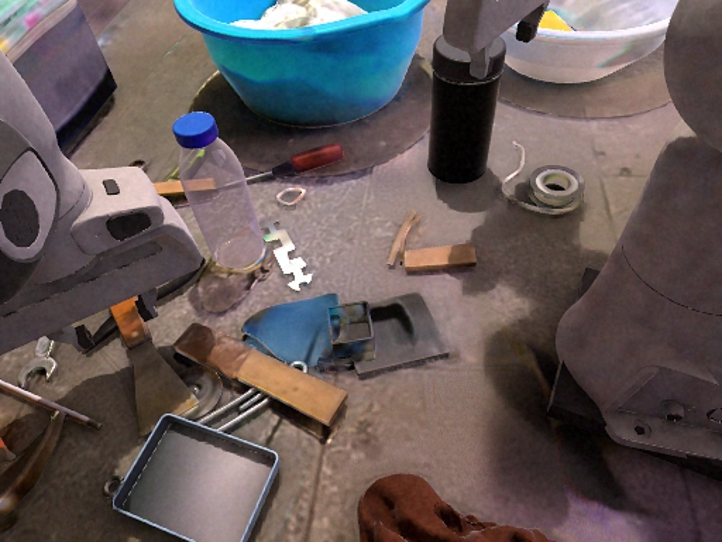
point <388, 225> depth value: 63.6 centimetres
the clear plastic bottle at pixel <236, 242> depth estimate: 56.2 centimetres
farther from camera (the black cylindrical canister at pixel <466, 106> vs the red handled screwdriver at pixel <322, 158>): The red handled screwdriver
